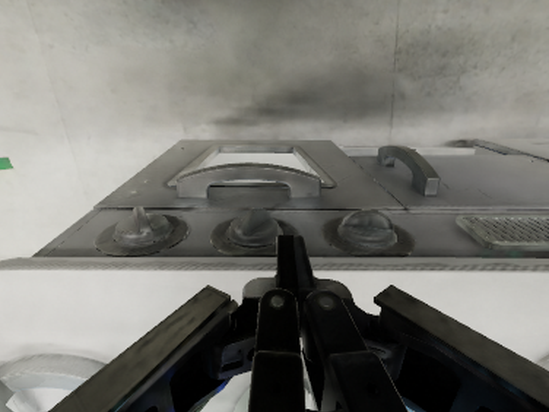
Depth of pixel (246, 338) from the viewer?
It's about 0.091 meters away.

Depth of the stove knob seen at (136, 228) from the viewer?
It's about 0.195 meters away.

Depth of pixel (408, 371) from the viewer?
It's about 0.101 meters away.

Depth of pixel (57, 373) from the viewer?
It's about 0.170 meters away.

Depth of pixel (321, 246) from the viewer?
It's about 0.198 meters away.

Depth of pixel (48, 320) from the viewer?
It's about 0.171 meters away.

